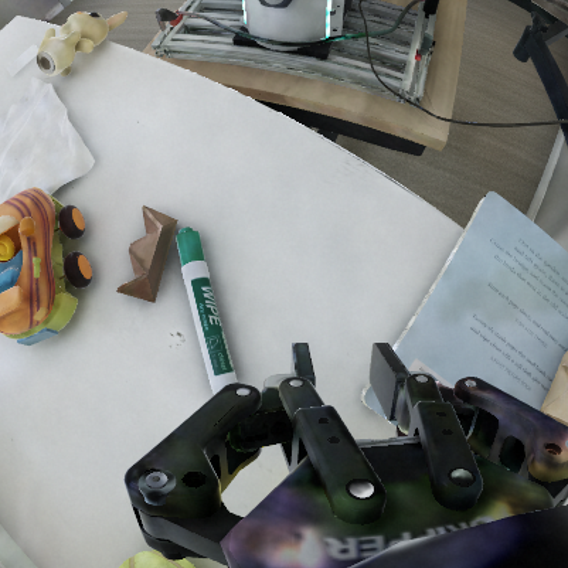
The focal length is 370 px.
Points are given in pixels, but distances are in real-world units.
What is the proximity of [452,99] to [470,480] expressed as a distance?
0.652 m

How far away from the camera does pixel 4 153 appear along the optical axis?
0.285 metres

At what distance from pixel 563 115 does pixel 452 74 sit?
1.064ft

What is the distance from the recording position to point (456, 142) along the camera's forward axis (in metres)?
1.453

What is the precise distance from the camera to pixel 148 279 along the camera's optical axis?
230mm

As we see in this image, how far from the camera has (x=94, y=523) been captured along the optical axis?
208mm

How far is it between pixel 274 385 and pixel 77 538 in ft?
0.780

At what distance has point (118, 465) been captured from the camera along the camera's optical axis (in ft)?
0.721

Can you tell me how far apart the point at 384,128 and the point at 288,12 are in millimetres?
244

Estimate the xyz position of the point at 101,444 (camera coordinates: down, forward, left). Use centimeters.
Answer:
(11.5, 22.4, 13.2)

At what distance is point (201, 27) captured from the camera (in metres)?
0.583

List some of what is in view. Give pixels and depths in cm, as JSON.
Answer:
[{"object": "green whiteboard marker", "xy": [210, 326], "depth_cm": 22.3}, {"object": "orange toy car", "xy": [30, 312], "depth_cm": 20.3}, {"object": "white crumpled cloth", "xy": [24, 143], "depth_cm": 28.9}, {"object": "yellow toy", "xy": [87, 24], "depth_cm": 29.2}]

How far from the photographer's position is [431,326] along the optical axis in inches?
8.51

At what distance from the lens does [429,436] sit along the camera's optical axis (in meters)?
0.086

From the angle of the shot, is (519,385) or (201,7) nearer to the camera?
(519,385)

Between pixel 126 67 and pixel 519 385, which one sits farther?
pixel 126 67

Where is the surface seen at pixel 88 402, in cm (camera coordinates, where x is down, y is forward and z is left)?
(8.7, 23.2, 14.3)
